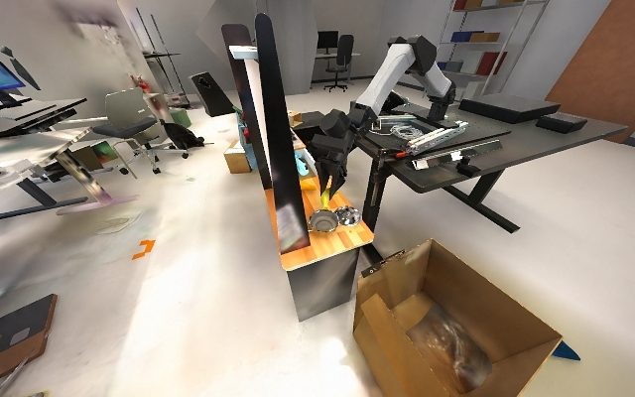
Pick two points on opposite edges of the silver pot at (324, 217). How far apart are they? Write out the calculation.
True size ~ 9.8 cm
Edges: (309, 219), (338, 225)
Size in pixels = sqrt((338 - 309)**2 + (225 - 219)**2) = 30 px
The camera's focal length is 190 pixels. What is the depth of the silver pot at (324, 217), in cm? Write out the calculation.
Distance from the camera = focal length * true size / size in pixels = 190 * 9.8 / 30 = 62.1 cm
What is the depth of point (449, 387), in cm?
73.5
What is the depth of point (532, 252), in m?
1.178
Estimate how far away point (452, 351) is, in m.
0.806
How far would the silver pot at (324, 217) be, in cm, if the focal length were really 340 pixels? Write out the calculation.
Distance from the camera = focal length * true size / size in pixels = 340 * 9.8 / 30 = 111.1 cm
